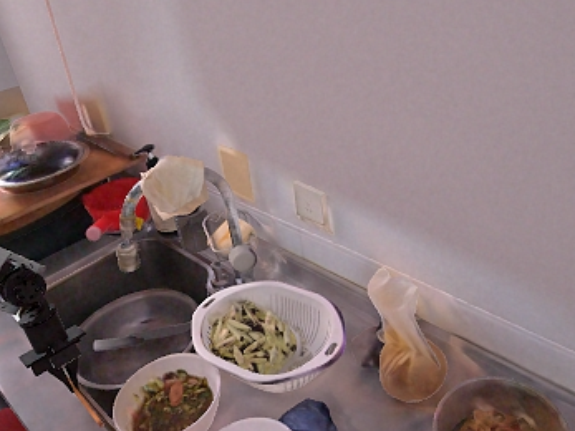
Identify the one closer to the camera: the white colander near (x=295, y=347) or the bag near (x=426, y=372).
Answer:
The bag sits closer.
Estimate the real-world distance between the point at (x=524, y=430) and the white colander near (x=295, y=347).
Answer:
roughly 1.5 ft
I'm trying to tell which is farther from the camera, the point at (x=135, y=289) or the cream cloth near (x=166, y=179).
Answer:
I'd go with the point at (x=135, y=289).
